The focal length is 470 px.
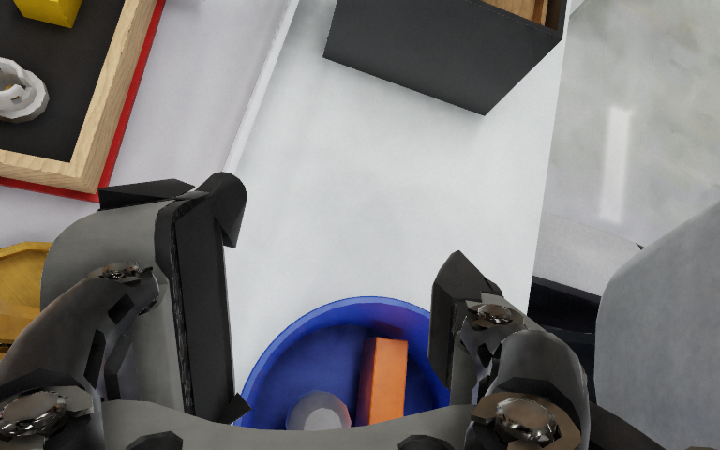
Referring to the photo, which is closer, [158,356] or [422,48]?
[158,356]

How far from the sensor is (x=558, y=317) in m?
0.873

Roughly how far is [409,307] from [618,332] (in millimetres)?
185

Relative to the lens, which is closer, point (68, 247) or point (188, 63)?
point (68, 247)

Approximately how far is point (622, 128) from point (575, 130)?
165mm

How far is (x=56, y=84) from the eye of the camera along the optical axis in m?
0.276

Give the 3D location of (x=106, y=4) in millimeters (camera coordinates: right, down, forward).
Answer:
(-161, -140, 297)

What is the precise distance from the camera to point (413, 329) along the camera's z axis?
25.4 cm

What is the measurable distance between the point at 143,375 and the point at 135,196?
0.034 metres

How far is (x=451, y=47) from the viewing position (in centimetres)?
29.3

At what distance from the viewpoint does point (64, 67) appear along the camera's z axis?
280 mm

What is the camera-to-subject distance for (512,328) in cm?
6.6

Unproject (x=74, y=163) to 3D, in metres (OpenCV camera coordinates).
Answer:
(-0.148, -0.032, 0.242)

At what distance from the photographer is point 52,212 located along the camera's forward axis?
0.262 meters

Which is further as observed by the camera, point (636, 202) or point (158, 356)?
point (636, 202)

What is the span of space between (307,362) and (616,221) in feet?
4.153

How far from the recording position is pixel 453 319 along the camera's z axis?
9.8cm

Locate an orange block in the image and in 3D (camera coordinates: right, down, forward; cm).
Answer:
(374, 376), at (0.8, 8.1, 24.9)

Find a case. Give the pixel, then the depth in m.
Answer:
(397, 39), 0.298 m
